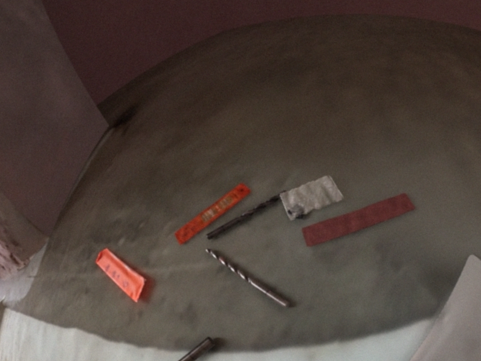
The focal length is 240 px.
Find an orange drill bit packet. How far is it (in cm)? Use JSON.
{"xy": [206, 216], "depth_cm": 27.0}
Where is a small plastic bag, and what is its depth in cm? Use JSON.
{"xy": [311, 199], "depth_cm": 24.2}
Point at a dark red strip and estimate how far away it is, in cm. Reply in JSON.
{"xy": [341, 228], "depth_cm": 21.6}
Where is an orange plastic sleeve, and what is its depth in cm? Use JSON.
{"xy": [119, 269], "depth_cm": 24.5}
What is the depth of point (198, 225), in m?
0.265
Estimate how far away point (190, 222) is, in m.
0.273
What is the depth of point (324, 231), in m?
0.219
